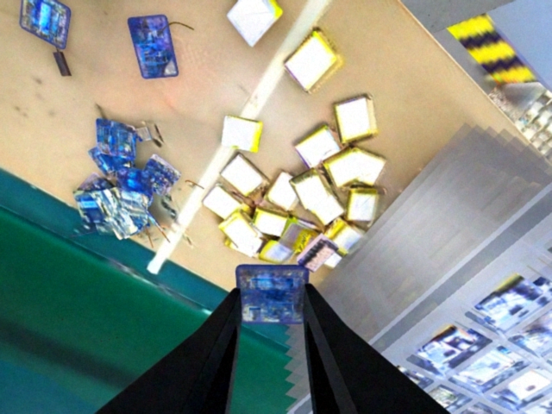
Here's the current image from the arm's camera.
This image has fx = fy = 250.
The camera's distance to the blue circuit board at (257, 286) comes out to 4.0 inches.
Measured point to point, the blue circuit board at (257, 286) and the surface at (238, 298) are 0.3 inches apart.
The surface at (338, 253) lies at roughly 10.4 inches from the camera.
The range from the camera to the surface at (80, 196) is 9.2 inches.
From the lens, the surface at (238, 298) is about 3.9 inches away.
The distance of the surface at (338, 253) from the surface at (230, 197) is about 5.0 inches.
